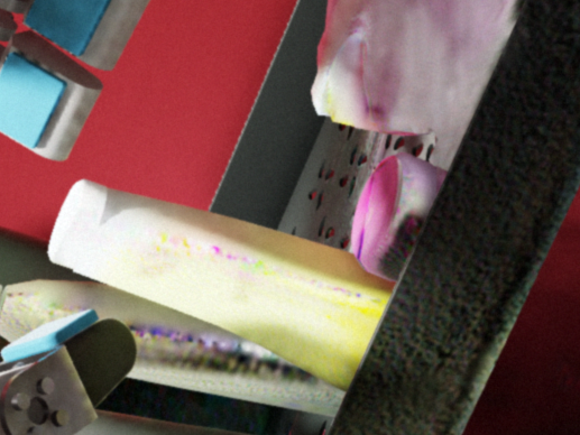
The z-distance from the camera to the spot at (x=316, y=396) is 40 cm.
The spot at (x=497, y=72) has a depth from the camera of 33 cm.
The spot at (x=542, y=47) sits 33 cm from the camera.
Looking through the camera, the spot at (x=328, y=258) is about 36 cm away.
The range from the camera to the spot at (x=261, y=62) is 54 cm.
